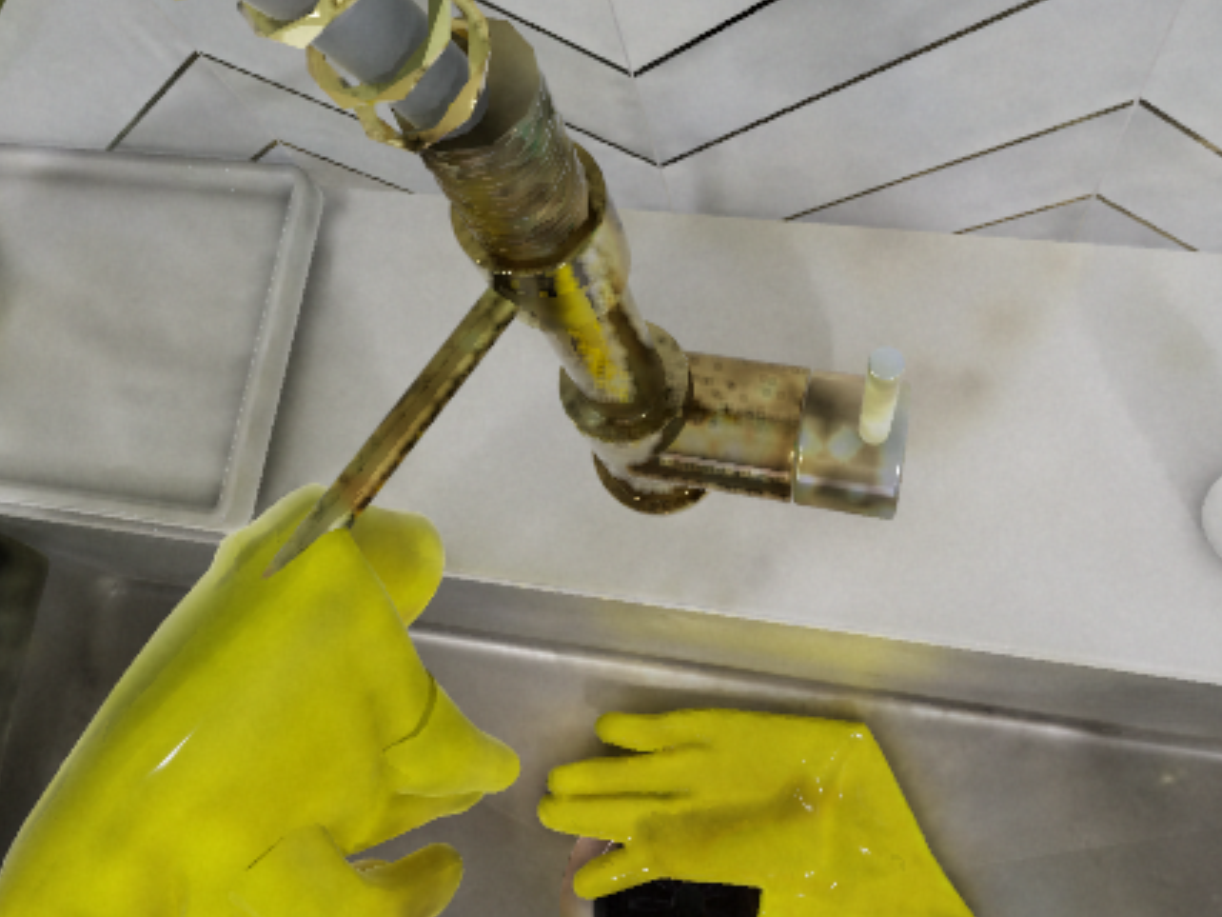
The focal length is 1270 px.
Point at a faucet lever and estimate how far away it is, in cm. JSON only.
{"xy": [843, 404], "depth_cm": 38.2}
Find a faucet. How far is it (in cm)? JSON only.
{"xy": [526, 238], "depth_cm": 24.5}
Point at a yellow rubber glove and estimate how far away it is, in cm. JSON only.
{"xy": [803, 827], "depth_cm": 62.7}
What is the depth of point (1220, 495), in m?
0.403
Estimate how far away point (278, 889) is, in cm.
26.8
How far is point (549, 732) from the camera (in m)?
0.667
